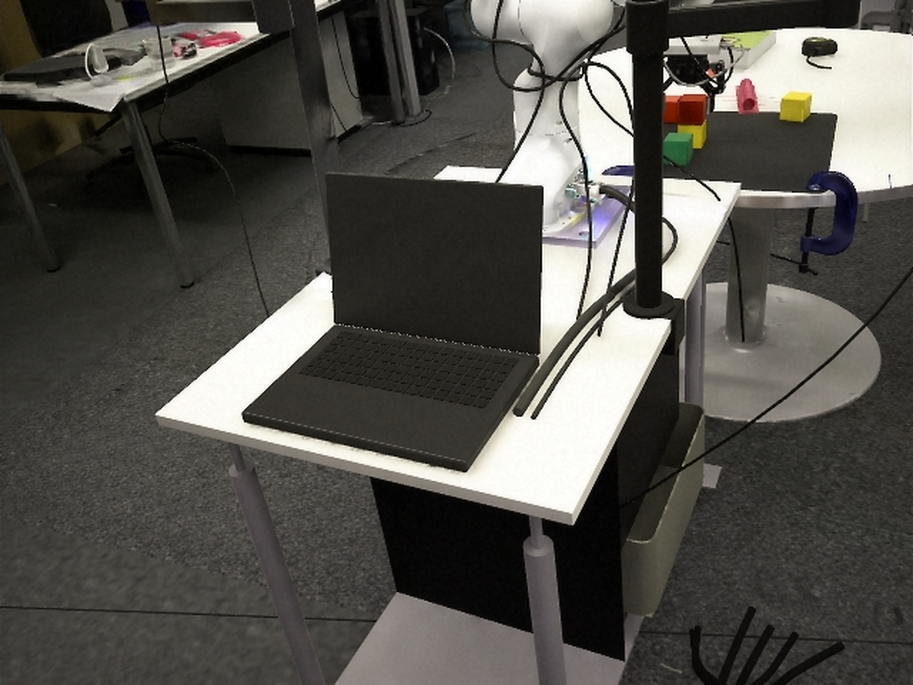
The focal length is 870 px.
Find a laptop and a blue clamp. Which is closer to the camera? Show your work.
Laptop: pixel (437, 414), depth ≈ 107.5 cm
Blue clamp: pixel (848, 191), depth ≈ 154.3 cm
Depths: 107.5 < 154.3
Answer: laptop
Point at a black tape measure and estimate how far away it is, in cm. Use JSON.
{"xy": [812, 47], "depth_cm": 223.9}
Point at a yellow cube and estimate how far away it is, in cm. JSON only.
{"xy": [796, 110], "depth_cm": 185.9}
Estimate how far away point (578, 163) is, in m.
1.500
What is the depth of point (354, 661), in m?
1.632
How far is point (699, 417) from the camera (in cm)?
172.9
